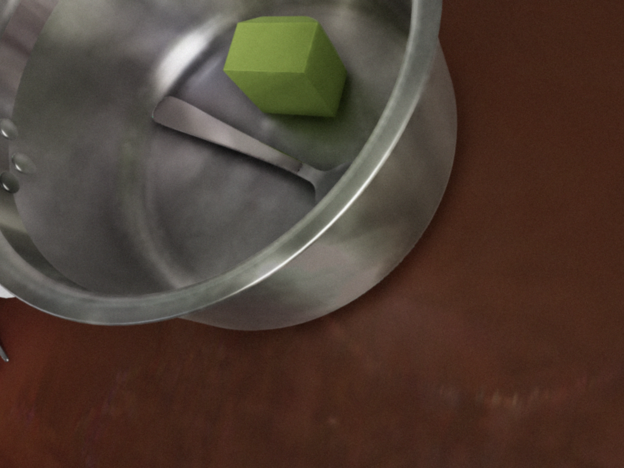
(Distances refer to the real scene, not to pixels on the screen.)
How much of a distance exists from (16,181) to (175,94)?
88mm

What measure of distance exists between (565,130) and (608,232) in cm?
3.7

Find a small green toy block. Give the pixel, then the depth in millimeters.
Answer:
(276,53), 211 millimeters

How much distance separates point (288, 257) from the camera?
135mm

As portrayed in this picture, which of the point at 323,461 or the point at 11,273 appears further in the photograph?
the point at 323,461

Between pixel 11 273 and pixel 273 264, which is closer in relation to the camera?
pixel 273 264

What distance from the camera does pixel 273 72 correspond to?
0.21 metres

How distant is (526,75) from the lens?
21.4 cm

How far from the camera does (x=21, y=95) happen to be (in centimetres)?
21.3

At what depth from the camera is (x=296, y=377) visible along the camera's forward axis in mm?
214

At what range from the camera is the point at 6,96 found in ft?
0.68

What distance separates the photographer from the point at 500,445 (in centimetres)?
18.3

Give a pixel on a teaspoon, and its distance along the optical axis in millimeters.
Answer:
[220,133], 242 millimeters

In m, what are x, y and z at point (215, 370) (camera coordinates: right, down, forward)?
(-0.035, 0.050, 0.226)

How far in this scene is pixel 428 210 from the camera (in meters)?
0.19

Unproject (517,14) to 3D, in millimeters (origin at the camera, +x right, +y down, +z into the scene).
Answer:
(74, -79, 222)

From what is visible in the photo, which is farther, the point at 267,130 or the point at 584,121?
the point at 267,130

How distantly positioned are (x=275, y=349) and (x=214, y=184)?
70 millimetres

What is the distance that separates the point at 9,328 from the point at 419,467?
7.27 inches
